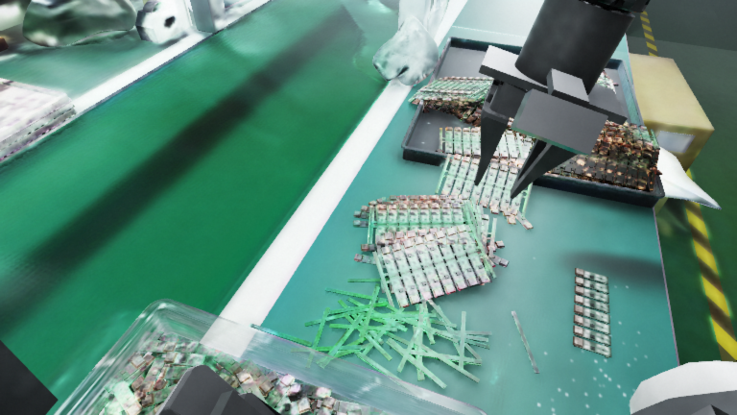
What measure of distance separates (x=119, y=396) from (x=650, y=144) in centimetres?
63.0

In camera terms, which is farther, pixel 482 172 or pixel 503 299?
pixel 503 299

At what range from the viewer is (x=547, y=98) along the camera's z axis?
234mm

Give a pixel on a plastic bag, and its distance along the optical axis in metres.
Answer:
[416, 43], 0.708 metres

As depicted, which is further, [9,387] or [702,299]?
[702,299]

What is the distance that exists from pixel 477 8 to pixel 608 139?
640mm

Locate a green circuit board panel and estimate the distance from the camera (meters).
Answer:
(425,257), 0.436 meters

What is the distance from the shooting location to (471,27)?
3.130 ft

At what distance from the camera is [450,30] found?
0.939 metres

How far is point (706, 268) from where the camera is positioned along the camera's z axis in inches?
57.15

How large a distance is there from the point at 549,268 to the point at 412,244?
149 mm

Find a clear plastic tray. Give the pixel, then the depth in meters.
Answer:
(283, 351), 0.349 meters

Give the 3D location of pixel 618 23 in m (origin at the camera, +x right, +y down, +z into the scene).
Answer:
(0.155, -0.114, 0.268)

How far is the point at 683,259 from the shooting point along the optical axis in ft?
4.851

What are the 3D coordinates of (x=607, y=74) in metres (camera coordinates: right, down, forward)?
(0.437, -0.242, 0.786)

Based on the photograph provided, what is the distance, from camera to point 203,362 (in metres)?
0.348

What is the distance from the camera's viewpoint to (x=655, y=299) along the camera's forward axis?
0.428m

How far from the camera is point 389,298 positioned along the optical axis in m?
0.417

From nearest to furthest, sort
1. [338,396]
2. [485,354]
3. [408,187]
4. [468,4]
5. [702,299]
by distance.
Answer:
1. [338,396]
2. [485,354]
3. [408,187]
4. [468,4]
5. [702,299]

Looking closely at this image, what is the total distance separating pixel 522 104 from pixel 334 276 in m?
0.263
